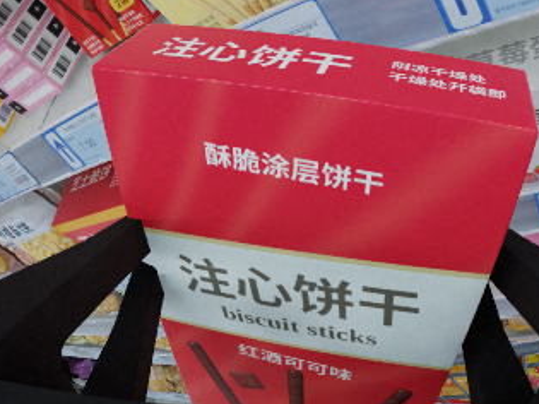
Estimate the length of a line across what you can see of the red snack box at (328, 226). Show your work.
True size ≈ 8.1 cm
Opposite edges: (109, 147), (486, 284)
Size in the image = √((486 − 109)² + (284 − 147)²) = 401 px
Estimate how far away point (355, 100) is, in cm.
7.8
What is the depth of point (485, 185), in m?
0.080
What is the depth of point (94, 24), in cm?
33.9
